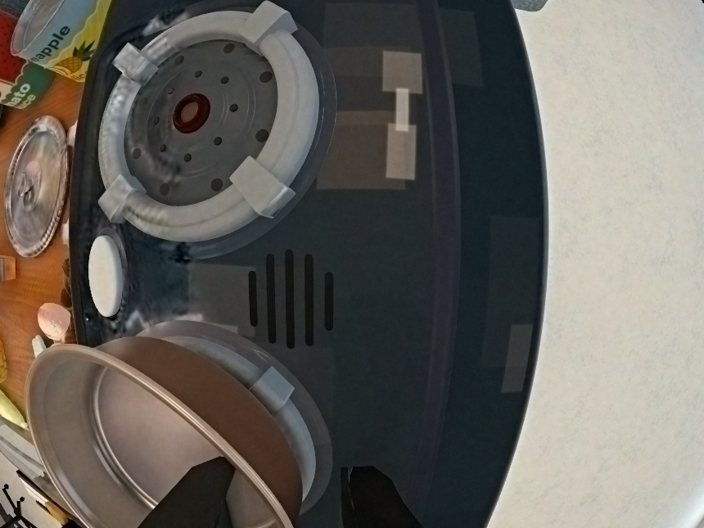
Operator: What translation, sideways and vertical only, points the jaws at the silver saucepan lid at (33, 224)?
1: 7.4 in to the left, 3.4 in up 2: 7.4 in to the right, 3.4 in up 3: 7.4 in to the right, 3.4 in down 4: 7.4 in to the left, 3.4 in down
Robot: 1
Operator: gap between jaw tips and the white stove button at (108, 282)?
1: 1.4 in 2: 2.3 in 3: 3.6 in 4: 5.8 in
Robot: 3
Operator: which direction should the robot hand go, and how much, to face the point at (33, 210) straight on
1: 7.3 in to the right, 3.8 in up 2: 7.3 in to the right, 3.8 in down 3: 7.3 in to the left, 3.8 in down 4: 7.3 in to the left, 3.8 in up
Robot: 4
